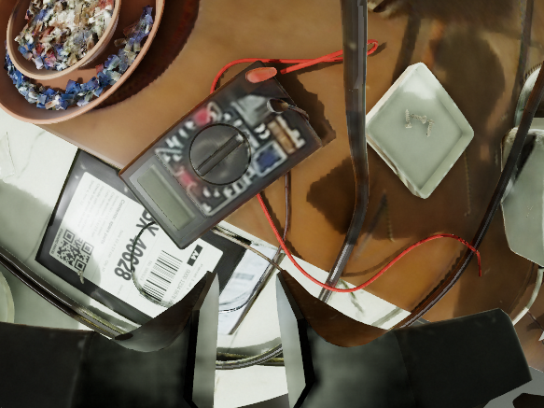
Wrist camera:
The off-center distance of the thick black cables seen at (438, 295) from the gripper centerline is 18 centimeters right.
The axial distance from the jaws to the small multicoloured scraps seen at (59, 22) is 14 centimeters.
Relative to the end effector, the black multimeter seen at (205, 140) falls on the left.
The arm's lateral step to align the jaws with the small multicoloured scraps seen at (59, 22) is 13 centimeters left.
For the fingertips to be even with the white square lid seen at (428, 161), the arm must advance 10 centimeters.
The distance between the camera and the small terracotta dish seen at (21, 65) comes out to 16 centimeters.
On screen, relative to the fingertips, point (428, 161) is higher.
